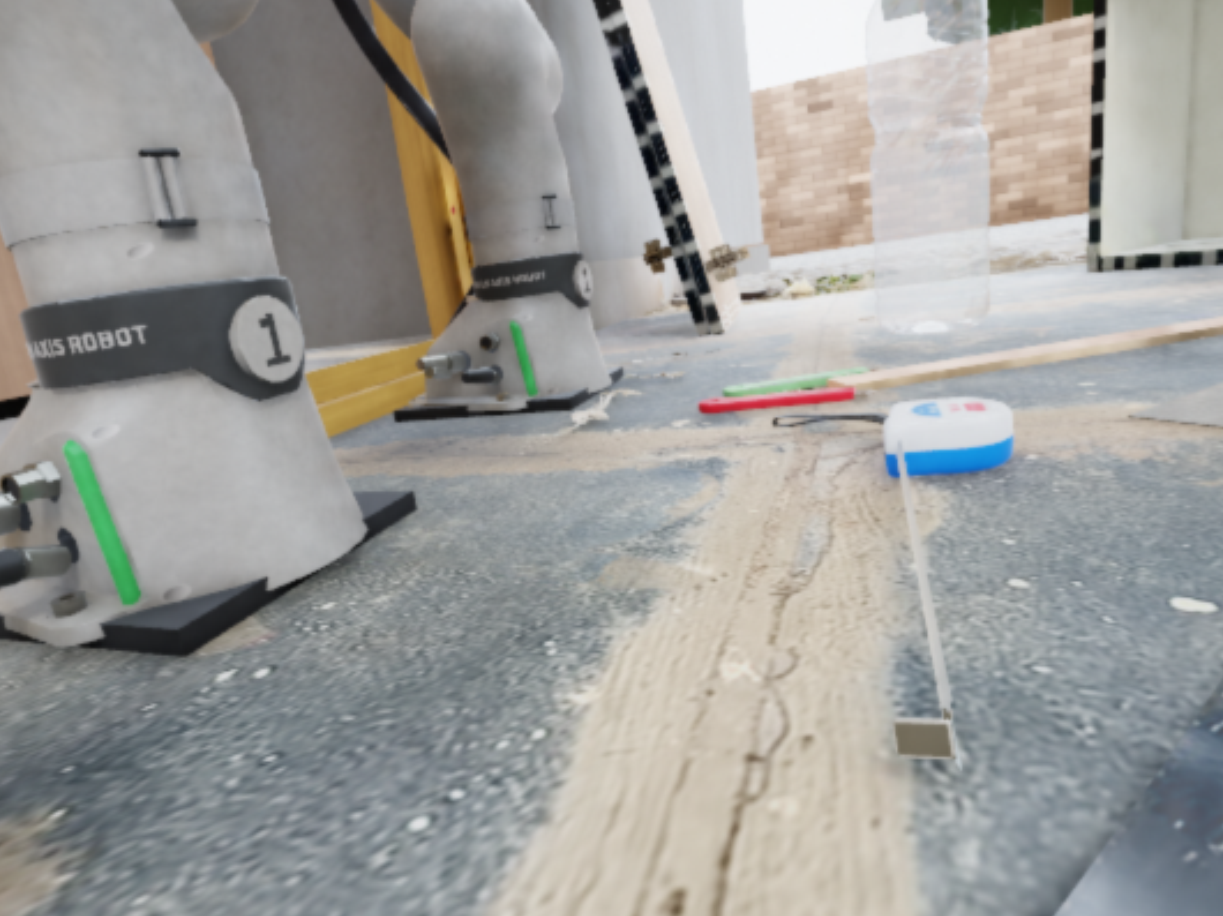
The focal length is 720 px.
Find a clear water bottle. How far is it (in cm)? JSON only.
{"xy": [949, 47], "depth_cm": 55.8}
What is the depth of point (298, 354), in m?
0.35
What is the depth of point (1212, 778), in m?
0.15
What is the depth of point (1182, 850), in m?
0.14
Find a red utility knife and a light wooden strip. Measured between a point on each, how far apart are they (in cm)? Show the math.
Red utility knife: at (785, 398), depth: about 55.9 cm
Light wooden strip: at (1007, 356), depth: about 59.0 cm
Gap in the image plane: about 19.5 cm
Depth gap = 59.0 - 55.9 = 3.1 cm
Total distance = sqrt(gap in the image plane^2 + depth gap^2) = sqrt(19.5^2 + 3.1^2) = 19.7 cm
